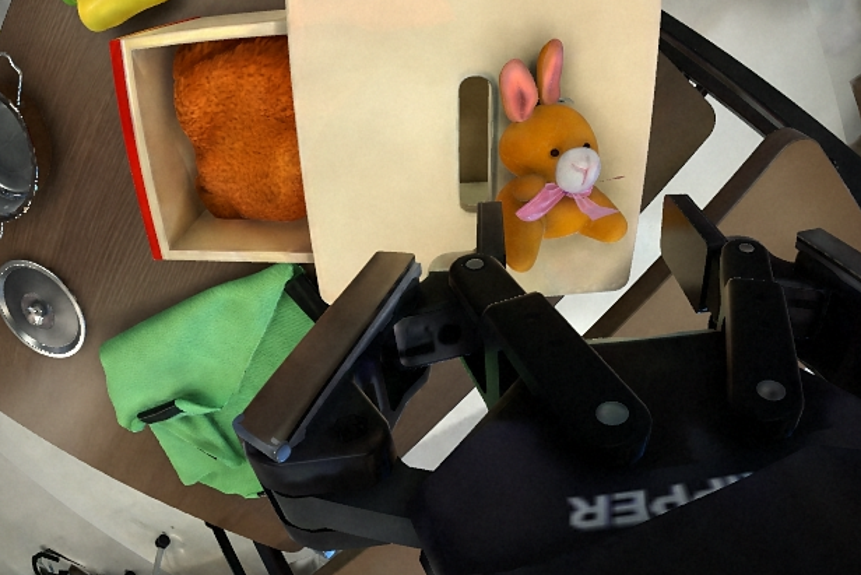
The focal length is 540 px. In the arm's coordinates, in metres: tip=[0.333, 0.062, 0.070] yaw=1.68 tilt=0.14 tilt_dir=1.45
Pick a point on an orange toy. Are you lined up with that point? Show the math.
Orange toy: pixel (552, 172)
Going straight down, the gripper lands at: (558, 184)
Offset right in the picture ≈ -0.002 m
Offset up in the picture ≈ 0.003 m
Picture right, in the arm's axes = (cos(yaw), sin(yaw)) = (cos(1.68), sin(1.68)) = (-0.109, 0.994)
Picture up, in the arm's axes = (-sin(yaw), cos(yaw)) = (-0.994, -0.109)
Move = offset right × picture right + offset up × picture up = -0.002 × (-0.109, 0.994) + 0.003 × (-0.994, -0.109) = (-0.003, -0.002) m
Goal = tip + move = (0.333, 0.062) + (-0.003, -0.002) = (0.330, 0.060) m
Distance to move = √((-0.003)² + (-0.002)²) = 0.004 m
Lined up (within 0.02 m)? 0.004 < 0.02, so yes
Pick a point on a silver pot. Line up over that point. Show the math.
Silver pot: pixel (2, 125)
Going straight down, the gripper lands at: (558, 184)
Offset right in the picture ≈ -0.352 m
Offset up in the picture ≈ 0.035 m
Picture right, in the arm's axes = (cos(yaw), sin(yaw)) = (cos(1.68), sin(1.68)) = (-0.109, 0.994)
Picture up, in the arm's axes = (-sin(yaw), cos(yaw)) = (-0.994, -0.109)
Move = offset right × picture right + offset up × picture up = -0.352 × (-0.109, 0.994) + 0.035 × (-0.994, -0.109) = (0.004, -0.354) m
Goal = tip + move = (0.333, 0.062) + (0.004, -0.354) = (0.337, -0.292) m
Distance to move = √(0.004² + (-0.354)²) = 0.354 m
Lined up before the move (within 0.02 m)? 0.354 ≥ 0.02, so no
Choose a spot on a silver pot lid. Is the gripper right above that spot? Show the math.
Silver pot lid: pixel (52, 308)
Going straight down, the gripper lands at: (558, 184)
Offset right in the picture ≈ -0.369 m
Offset up in the picture ≈ -0.117 m
Picture right, in the arm's axes = (cos(yaw), sin(yaw)) = (cos(1.68), sin(1.68)) = (-0.109, 0.994)
Picture up, in the arm's axes = (-sin(yaw), cos(yaw)) = (-0.994, -0.109)
Move = offset right × picture right + offset up × picture up = -0.369 × (-0.109, 0.994) + (-0.117) × (-0.994, -0.109) = (0.157, -0.354) m
Goal = tip + move = (0.333, 0.062) + (0.157, -0.354) = (0.490, -0.292) m
Distance to move = √(0.157² + (-0.354)²) = 0.387 m
Lined up (within 0.02 m)? 0.387 ≥ 0.02, so no
